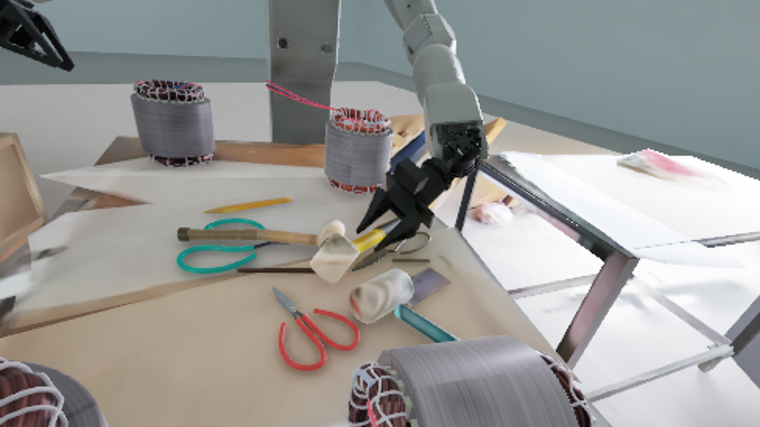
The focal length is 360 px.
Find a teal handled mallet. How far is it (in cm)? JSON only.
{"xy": [393, 282], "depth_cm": 47.7}
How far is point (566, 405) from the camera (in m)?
0.24
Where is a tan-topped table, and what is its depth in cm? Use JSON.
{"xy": [756, 218], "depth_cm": 108.7}
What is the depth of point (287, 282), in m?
0.52
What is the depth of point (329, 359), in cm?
42.0
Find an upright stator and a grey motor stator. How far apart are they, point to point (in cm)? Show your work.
Upright stator: pixel (173, 122), depth ≈ 73.0 cm
Grey motor stator: pixel (346, 170), depth ≈ 76.3 cm
Offset in the image plane ≈ 35.4 cm
Depth offset = 76.3 - 73.0 = 3.3 cm
Straight-line distance = √(offset in the image plane² + depth offset²) = √(35.4² + 3.3²) = 35.6 cm
